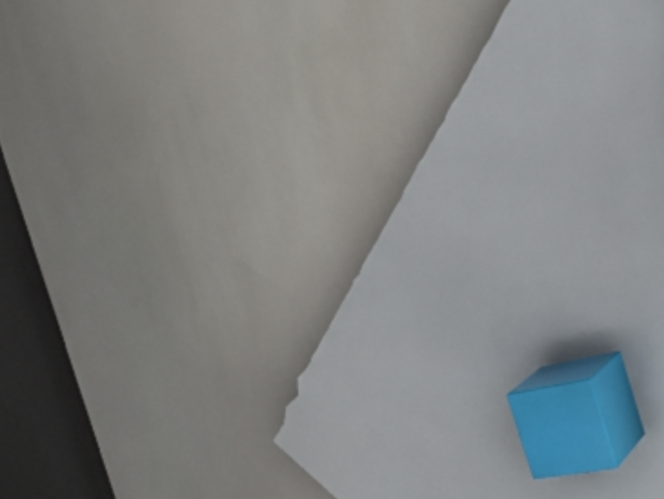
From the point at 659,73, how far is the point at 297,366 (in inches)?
5.04

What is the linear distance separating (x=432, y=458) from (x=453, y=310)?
1.58 inches

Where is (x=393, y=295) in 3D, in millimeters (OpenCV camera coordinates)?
(15, 11, 241)

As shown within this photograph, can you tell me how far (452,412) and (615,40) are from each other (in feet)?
0.311

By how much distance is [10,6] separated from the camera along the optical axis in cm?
30.7

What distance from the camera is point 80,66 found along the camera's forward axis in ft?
0.972

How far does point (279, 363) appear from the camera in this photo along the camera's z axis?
0.279 meters

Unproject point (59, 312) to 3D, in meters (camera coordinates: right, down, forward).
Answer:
(-0.087, 0.021, 0.325)

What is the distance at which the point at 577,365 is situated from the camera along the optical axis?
0.211m

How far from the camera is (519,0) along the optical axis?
210mm

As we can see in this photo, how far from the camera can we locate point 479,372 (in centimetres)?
23.2

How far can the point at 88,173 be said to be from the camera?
0.997 ft

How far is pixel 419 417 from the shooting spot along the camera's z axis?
0.802 feet

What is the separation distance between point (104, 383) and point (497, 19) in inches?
6.85
